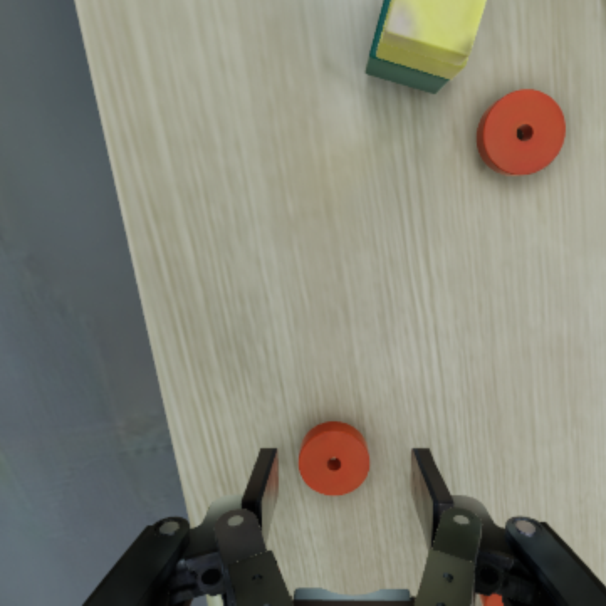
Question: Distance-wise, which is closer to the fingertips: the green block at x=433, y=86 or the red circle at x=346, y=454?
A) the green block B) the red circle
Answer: B

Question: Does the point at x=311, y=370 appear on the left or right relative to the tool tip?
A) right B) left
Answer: B

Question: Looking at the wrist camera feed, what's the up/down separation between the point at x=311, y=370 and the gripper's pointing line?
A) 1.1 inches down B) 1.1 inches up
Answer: B

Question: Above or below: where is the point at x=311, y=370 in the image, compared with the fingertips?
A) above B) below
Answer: A

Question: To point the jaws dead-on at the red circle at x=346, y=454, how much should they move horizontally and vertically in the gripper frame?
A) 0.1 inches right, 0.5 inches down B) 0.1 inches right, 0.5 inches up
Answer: A

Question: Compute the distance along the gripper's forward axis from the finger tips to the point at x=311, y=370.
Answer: 1.4 inches.

